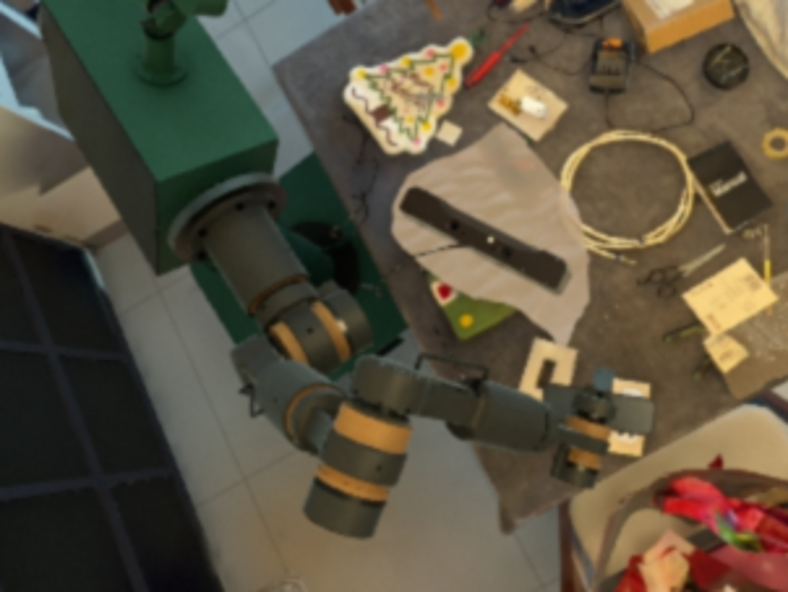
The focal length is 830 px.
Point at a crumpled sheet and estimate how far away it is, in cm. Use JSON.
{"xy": [470, 183], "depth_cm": 140.4}
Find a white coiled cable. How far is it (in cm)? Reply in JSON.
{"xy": [567, 183], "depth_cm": 136.8}
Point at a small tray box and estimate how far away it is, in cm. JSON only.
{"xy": [536, 129], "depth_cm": 140.7}
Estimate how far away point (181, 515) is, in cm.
210.4
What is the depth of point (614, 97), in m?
1.39
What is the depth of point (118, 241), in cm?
239.5
